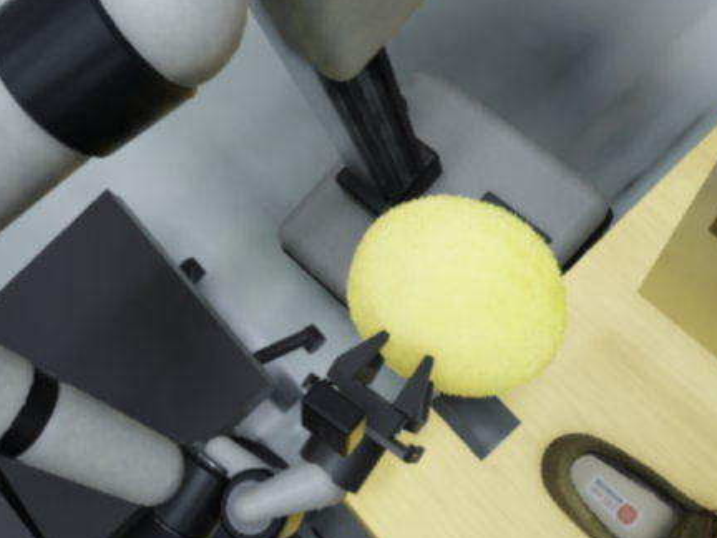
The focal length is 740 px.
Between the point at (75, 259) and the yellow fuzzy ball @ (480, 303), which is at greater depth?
the point at (75, 259)
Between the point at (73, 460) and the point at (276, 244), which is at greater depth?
the point at (276, 244)
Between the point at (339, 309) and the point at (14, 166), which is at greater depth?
the point at (339, 309)
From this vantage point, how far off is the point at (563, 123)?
approx. 1.59 metres
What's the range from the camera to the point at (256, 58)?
approx. 1.79 metres
